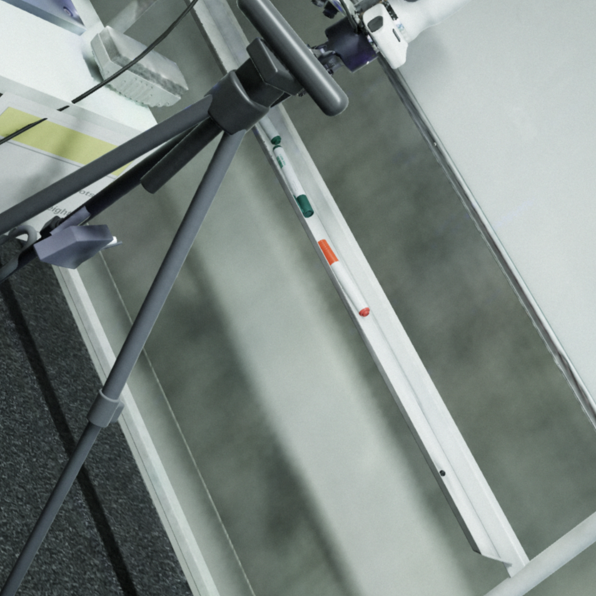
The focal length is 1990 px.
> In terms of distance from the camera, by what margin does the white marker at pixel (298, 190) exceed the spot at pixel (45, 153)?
Approximately 48 cm
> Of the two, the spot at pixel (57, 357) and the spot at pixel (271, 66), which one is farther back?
The spot at pixel (57, 357)
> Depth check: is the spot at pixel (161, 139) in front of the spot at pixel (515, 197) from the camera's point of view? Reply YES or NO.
YES
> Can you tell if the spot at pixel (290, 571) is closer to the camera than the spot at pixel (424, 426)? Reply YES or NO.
NO
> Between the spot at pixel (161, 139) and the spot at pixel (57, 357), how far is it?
Approximately 139 cm
